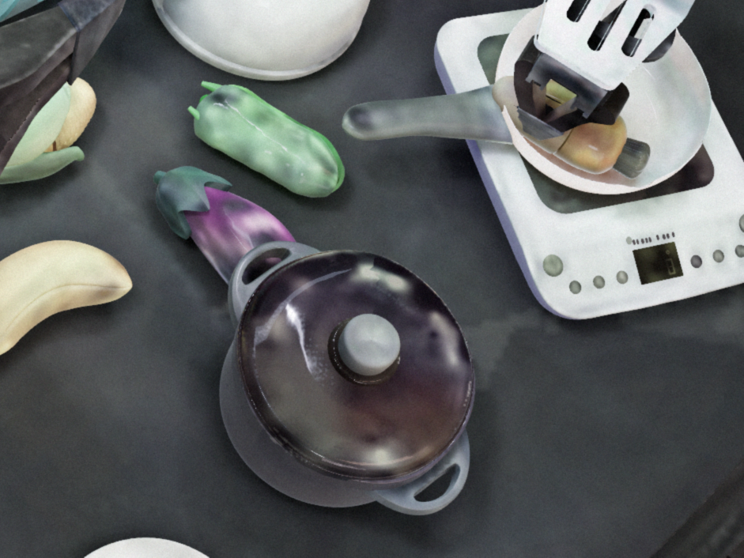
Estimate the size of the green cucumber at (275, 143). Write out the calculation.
Physical size ≈ 8.5 cm
Opposite edges: (199, 101), (343, 181)
Size in the image = sqrt((343 - 199)^2 + (181 - 101)^2) = 165 px
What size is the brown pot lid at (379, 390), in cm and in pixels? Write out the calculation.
Physical size ≈ 11.3 cm
Opposite edges: (266, 277), (441, 452)
Size in the image = sqrt((441 - 266)^2 + (452 - 277)^2) = 247 px
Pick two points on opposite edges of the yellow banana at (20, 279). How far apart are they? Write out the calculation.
Physical size ≈ 3.4 cm
Opposite edges: (8, 256), (43, 320)
Size in the image = sqrt((43 - 8)^2 + (320 - 256)^2) = 73 px
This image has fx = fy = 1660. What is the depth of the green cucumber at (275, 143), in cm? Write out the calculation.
Distance from the camera = focal length * physical size / size in the image = 1660 * 8.5 / 165 = 85.5 cm
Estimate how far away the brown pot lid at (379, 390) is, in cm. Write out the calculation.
Distance from the camera = focal length * physical size / size in the image = 1660 * 11.3 / 247 = 75.9 cm
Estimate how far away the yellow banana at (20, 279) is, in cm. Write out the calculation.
Distance from the camera = focal length * physical size / size in the image = 1660 * 3.4 / 73 = 77.3 cm
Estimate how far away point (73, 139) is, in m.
0.833
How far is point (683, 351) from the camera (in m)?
0.891
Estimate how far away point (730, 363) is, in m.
0.895
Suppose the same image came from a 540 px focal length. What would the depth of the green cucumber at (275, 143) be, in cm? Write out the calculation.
Distance from the camera = focal length * physical size / size in the image = 540 * 8.5 / 165 = 27.8 cm
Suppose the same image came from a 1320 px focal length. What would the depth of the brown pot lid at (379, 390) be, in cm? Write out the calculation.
Distance from the camera = focal length * physical size / size in the image = 1320 * 11.3 / 247 = 60.4 cm
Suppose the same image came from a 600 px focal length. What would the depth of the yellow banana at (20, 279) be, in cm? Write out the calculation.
Distance from the camera = focal length * physical size / size in the image = 600 * 3.4 / 73 = 27.9 cm
